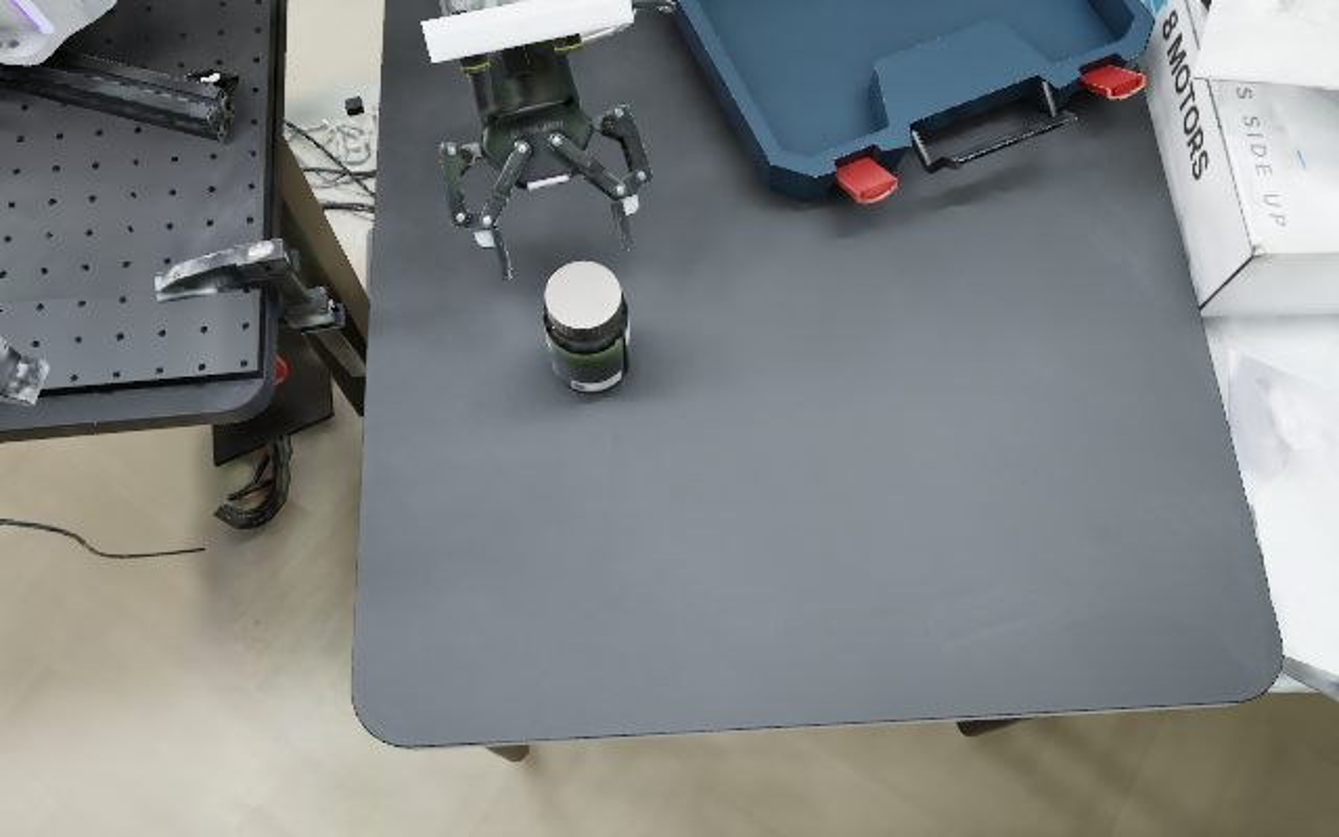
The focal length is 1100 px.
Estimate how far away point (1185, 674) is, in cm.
81.0
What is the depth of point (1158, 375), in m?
0.896
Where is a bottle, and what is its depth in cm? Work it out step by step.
Location: (591, 365)
Endpoints: (550, 351), (629, 340)
Size in pixels = √((629 − 550)² + (351 − 340)²) = 80 px
True size ≈ 6.0 cm
Depth = focal length × true size / size in pixels = 1100 × 6.0 / 80 = 82.5 cm
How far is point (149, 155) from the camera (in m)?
0.854
